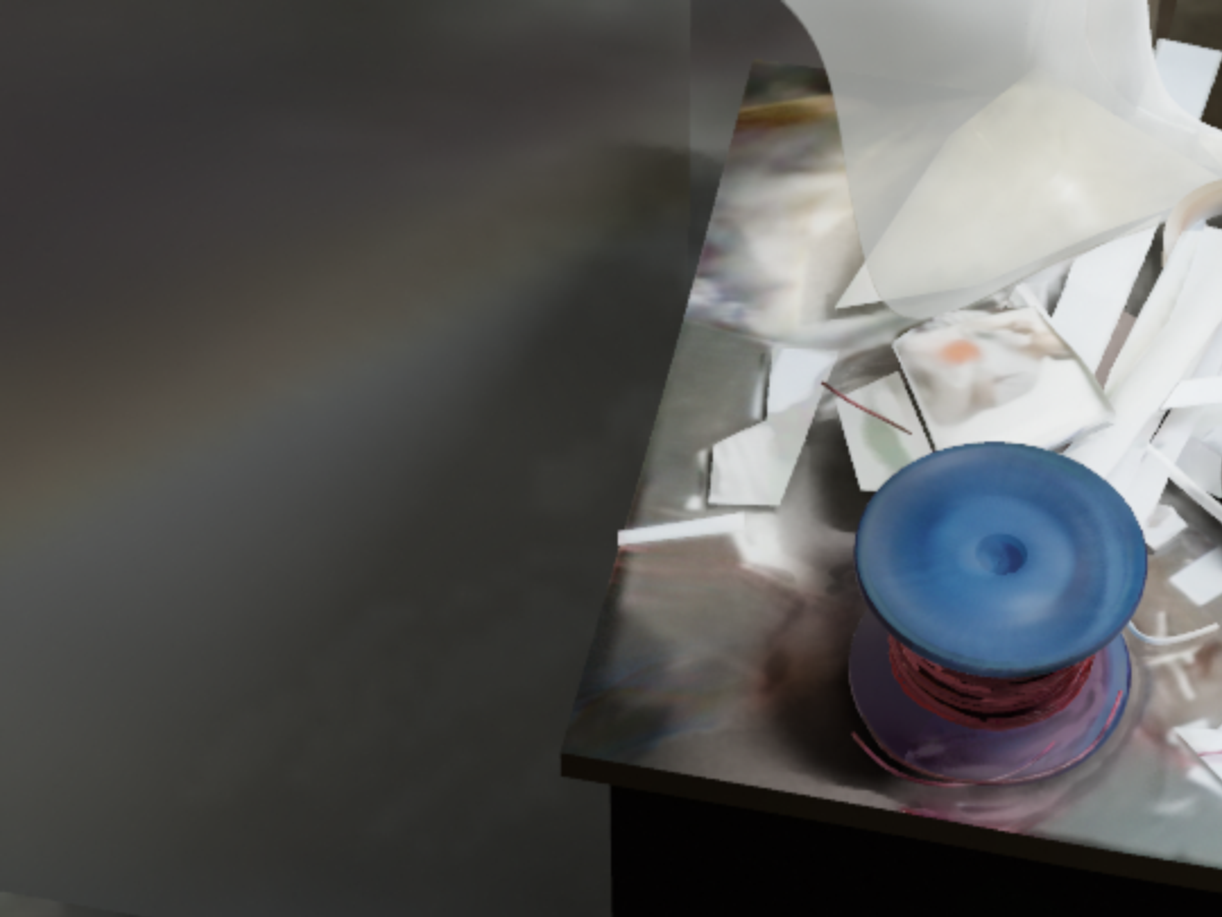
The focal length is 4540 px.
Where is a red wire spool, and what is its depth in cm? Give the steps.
Pixel: (974, 644)
Opposite edges: (991, 787), (1005, 441)
Size in the image = √((1005 − 991)² + (787 − 441)²) = 346 px
Physical size ≈ 17.0 cm
Distance = focal length × physical size / size in the image = 4540 × 17.0 / 346 = 223.1 cm
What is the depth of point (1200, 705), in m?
2.258
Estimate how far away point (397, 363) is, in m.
2.852
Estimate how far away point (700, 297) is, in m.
2.423
